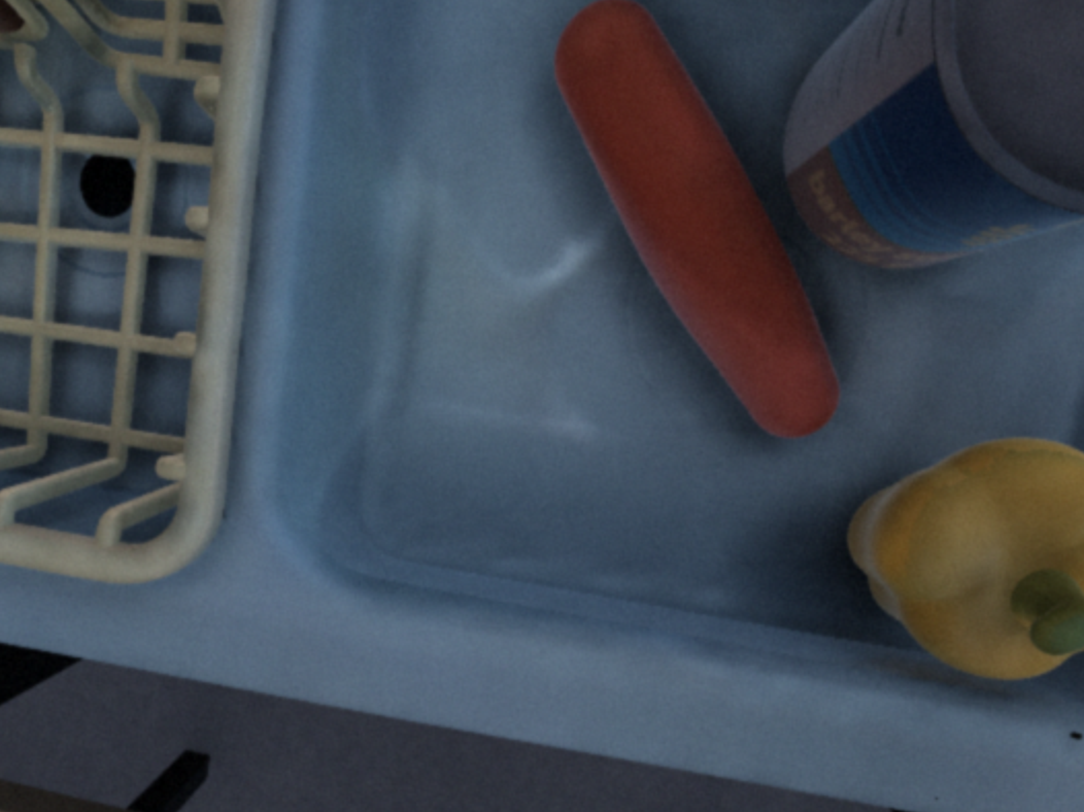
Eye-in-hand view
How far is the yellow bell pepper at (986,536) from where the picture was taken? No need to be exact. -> around 0.16 meters
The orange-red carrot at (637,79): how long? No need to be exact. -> around 0.11 meters
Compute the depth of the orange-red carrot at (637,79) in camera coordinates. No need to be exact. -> around 0.18 meters
